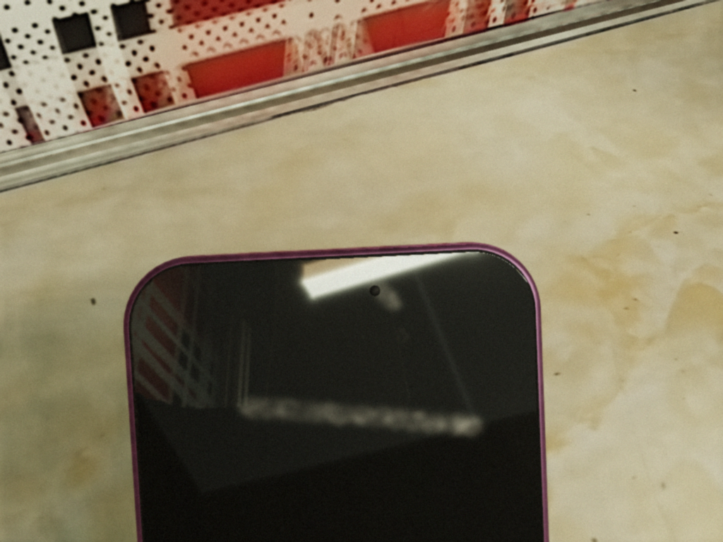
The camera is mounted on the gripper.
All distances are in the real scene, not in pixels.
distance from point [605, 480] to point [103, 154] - 303 millimeters
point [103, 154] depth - 439 millimeters
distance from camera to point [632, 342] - 334 millimeters
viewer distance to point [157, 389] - 138 millimeters
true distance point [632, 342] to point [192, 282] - 242 millimeters
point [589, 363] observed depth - 327 millimeters
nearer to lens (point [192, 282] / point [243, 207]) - Point [192, 282]
